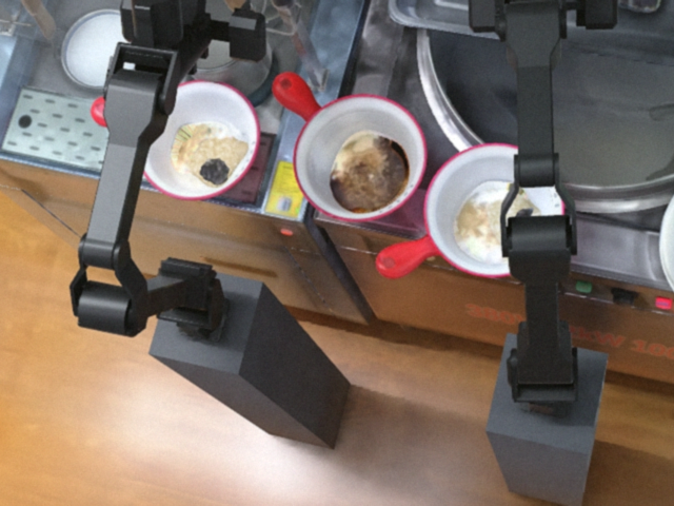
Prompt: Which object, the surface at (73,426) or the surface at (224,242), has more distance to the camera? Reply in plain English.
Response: Of the surface at (73,426) and the surface at (224,242), the more distant from the viewpoint is the surface at (73,426).

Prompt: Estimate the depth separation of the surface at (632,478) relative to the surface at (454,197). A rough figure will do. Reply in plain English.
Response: The depth of the surface at (632,478) exceeds that of the surface at (454,197) by 69 cm.

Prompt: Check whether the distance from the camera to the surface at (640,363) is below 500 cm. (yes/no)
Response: Yes

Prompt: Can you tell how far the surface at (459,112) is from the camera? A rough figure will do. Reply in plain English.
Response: From the lens, the surface at (459,112) is about 212 cm away.

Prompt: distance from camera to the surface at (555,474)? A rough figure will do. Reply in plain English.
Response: From where the picture was taken, the surface at (555,474) is about 207 cm away.

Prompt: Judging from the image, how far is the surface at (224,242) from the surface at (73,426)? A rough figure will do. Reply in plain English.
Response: The Euclidean distance from the surface at (224,242) to the surface at (73,426) measures 78 cm.

